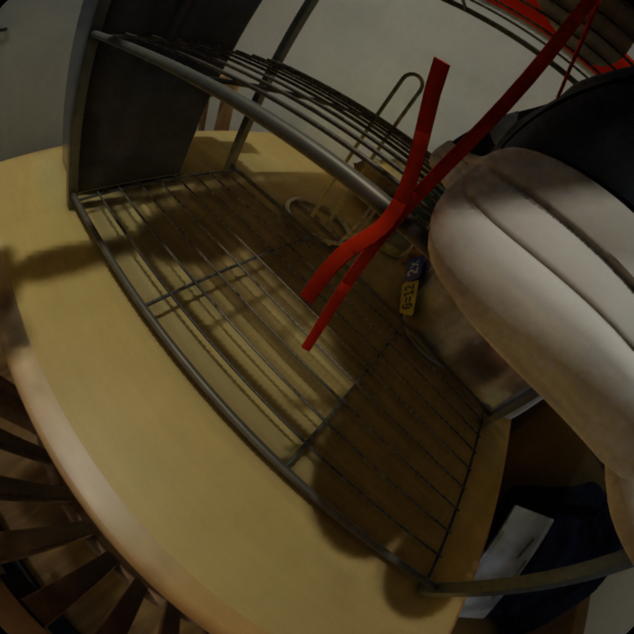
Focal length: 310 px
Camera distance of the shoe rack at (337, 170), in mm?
100

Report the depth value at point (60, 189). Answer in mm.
293

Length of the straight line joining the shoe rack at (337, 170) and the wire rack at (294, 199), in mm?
462

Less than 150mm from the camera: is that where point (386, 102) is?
No

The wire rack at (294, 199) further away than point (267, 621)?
Yes

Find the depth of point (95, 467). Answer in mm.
170

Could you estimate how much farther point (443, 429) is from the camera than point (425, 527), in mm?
106

